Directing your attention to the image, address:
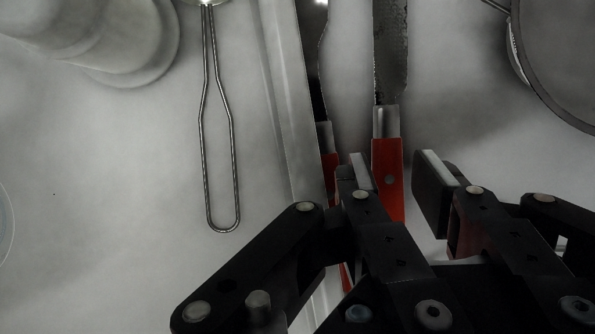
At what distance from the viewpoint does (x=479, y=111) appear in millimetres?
184

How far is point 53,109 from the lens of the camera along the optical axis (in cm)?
17.8

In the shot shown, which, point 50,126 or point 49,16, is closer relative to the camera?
point 49,16

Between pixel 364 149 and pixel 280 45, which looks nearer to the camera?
pixel 280 45

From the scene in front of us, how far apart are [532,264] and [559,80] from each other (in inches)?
4.99

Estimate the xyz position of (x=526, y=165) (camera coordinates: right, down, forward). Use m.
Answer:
(0.112, -0.001, 0.188)

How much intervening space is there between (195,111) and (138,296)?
0.318 feet

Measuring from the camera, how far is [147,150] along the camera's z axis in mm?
181

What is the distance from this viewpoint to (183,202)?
185mm

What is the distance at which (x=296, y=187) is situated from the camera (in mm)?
159

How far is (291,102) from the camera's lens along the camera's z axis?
15.3 cm

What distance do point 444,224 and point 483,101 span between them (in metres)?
0.08

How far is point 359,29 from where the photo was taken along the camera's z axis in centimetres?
17.8

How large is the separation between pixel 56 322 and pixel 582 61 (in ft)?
0.92

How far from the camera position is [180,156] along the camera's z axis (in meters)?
0.18

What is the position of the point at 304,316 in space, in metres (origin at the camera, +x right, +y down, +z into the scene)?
(0.004, 0.076, 0.193)

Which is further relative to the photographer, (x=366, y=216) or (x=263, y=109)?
(x=263, y=109)

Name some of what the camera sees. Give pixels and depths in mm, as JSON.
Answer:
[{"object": "small steel ladle", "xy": [208, 3], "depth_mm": 170}]
